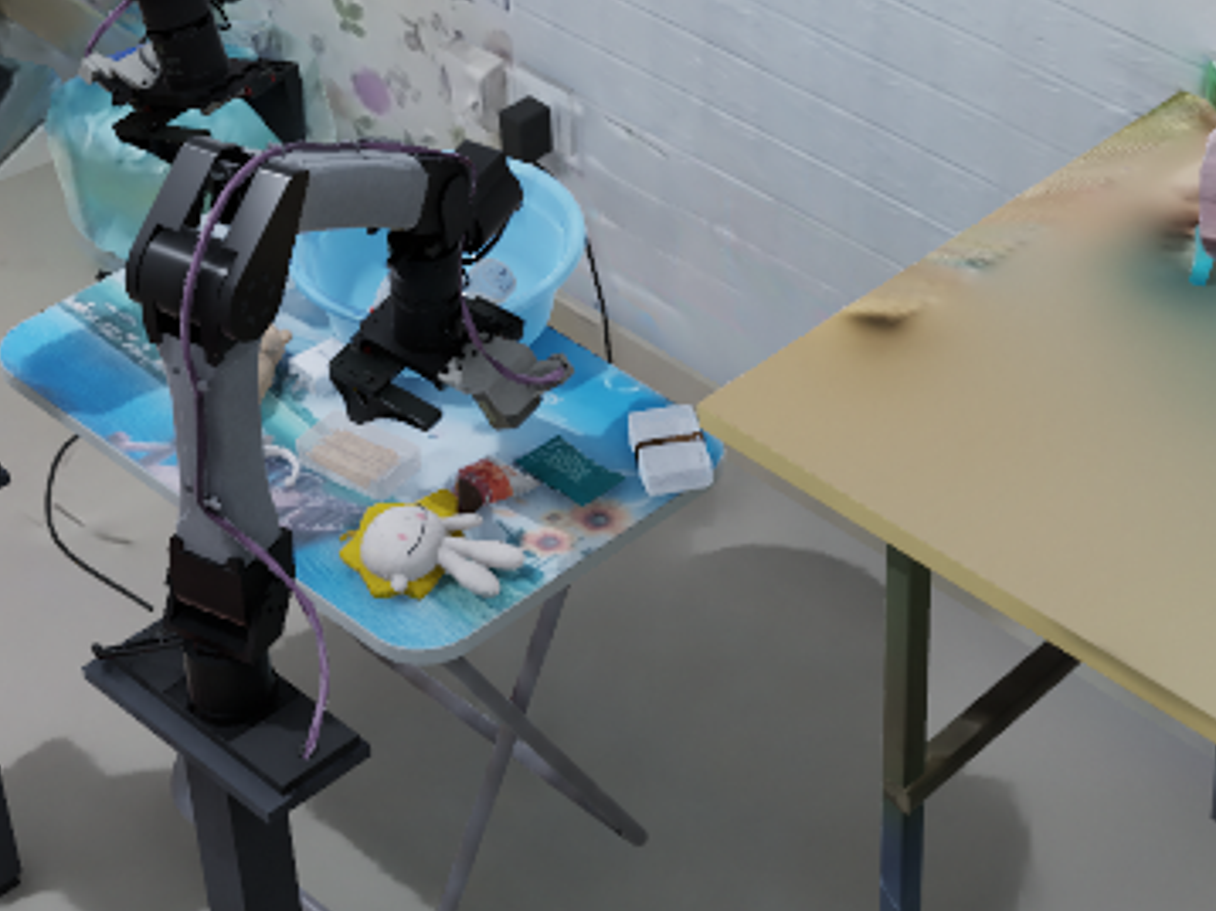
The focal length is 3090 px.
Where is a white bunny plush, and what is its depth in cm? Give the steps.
Pixel: (412, 569)
Opposite edges: (343, 549), (502, 542)
Span in the image = sqrt((502 - 343)**2 + (549 - 542)**2) = 159 px
True span ~ 12.9 cm
Distance = focal length * true span / span in the image = 3090 * 12.9 / 159 = 250.7 cm
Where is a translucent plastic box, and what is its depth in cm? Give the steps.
Pixel: (677, 470)
Opposite edges: (639, 473), (709, 461)
Span in the image = sqrt((709 - 639)**2 + (473 - 461)**2) = 71 px
True span ~ 5.9 cm
Distance = focal length * true span / span in the image = 3090 * 5.9 / 71 = 256.8 cm
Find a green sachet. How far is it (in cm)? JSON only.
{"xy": [548, 463], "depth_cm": 257.4}
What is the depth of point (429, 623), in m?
2.44
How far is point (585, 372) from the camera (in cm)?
269.7
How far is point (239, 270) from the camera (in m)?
2.10
